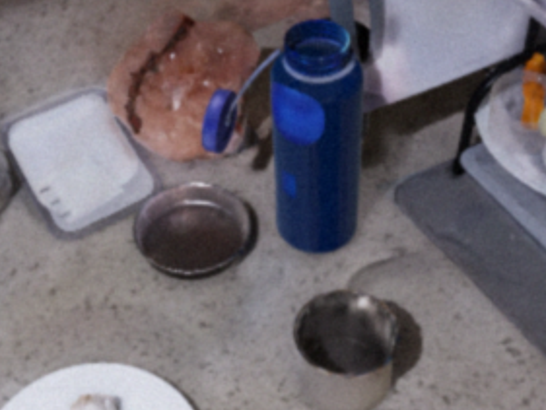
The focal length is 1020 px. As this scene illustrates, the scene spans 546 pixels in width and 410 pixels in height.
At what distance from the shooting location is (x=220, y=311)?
110.2cm

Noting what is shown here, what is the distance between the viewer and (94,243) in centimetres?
116.7

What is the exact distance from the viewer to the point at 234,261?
1.134 meters

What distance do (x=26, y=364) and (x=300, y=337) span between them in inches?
11.47

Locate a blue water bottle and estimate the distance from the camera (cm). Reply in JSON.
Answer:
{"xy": [329, 107], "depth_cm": 97.7}

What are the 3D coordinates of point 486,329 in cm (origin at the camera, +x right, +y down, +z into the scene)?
(21.9, 12.8, 108.5)

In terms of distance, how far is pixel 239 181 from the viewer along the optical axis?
122.9 centimetres

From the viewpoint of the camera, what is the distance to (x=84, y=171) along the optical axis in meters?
1.224

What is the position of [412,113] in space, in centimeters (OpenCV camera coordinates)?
(17.5, -11.5, 130.2)

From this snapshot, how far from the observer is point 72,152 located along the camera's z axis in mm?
1247

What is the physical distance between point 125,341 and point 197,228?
0.554ft

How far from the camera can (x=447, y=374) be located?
41.33 inches

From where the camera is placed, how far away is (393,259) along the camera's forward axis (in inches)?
45.17
